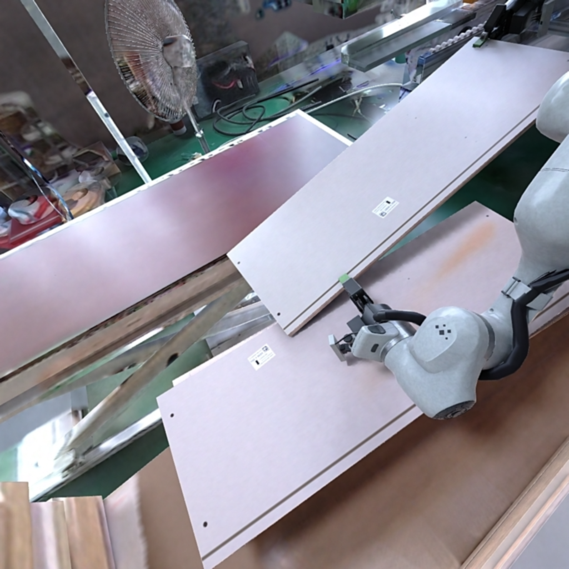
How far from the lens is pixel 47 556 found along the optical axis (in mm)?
536

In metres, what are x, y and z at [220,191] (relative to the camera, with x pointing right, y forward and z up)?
(-0.258, 1.190, 0.375)

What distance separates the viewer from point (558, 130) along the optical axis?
0.441m

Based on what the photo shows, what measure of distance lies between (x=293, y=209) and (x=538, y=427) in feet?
2.671

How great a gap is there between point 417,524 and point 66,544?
71.4cm

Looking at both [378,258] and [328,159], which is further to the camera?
[328,159]

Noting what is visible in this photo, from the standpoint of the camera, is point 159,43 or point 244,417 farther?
point 159,43

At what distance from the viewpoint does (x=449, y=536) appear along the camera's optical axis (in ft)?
1.979

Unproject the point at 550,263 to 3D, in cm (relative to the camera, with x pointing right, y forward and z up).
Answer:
(38.6, 42.5, 3.0)

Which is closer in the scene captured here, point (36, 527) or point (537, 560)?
point (537, 560)

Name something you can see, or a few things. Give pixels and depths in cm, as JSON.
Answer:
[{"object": "pedestal fan", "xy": [169, 59], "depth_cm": 175.2}, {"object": "board", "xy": [353, 185], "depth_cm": 84.1}, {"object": "long thin post", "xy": [124, 145], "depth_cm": 181.7}]

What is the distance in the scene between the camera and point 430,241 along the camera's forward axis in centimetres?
81.6

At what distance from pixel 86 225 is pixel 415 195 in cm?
126.0

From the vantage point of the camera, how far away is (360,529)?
2.082 feet

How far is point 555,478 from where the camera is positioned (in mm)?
568

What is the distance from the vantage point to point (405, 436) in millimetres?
714

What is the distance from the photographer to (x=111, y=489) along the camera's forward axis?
1451 millimetres

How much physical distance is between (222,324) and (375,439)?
1.033m
